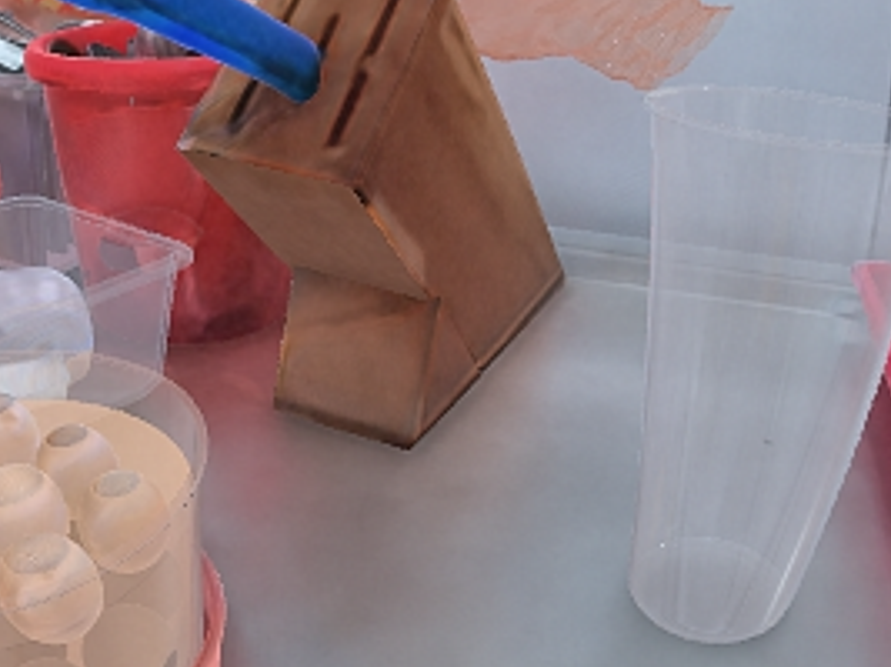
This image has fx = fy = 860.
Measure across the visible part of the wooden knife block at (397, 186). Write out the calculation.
Physical size ≈ 12.0 cm
Edges: (260, 237), (514, 143)
Size in the image = √((514 - 260)² + (237 - 143)²) = 271 px
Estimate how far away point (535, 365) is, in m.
0.419
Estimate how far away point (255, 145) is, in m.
0.290
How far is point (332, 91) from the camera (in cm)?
29.1
